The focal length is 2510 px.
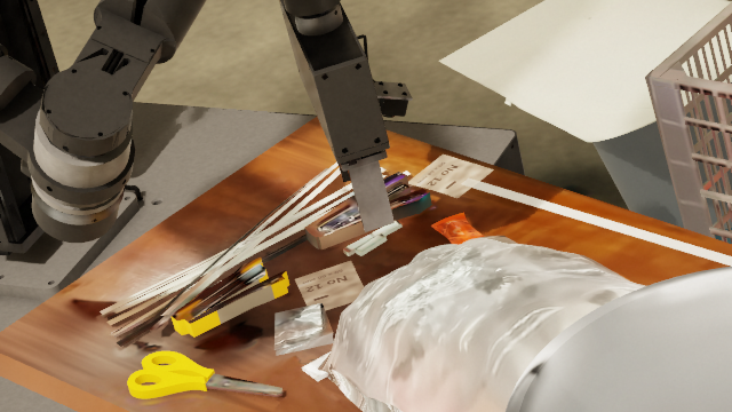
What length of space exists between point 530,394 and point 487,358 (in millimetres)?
144

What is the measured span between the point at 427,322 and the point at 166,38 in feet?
0.976

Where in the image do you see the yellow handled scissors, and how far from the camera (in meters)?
(178,378), 2.014 meters

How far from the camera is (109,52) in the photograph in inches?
71.15

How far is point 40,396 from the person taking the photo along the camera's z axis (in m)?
2.307

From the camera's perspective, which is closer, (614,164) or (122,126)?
(122,126)

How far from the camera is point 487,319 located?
189.4 cm

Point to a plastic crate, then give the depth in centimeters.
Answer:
(668,71), 242.6 centimeters

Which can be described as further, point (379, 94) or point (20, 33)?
point (20, 33)

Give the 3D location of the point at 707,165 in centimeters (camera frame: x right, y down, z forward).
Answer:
(33.2, -3.9, 244.2)

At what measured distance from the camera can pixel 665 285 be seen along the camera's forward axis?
1.793 m

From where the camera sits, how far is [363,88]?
76.42 inches

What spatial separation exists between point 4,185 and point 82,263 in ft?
0.389

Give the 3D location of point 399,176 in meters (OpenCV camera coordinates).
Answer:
(0.029, -0.025, 2.189)

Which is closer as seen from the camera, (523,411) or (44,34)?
(523,411)

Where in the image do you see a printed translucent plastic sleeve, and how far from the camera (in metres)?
(336,291), 2.082 metres

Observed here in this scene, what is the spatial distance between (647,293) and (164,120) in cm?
100.9

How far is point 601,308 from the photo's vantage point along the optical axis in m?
1.786

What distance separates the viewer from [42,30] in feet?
8.020

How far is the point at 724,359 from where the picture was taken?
5.916 ft
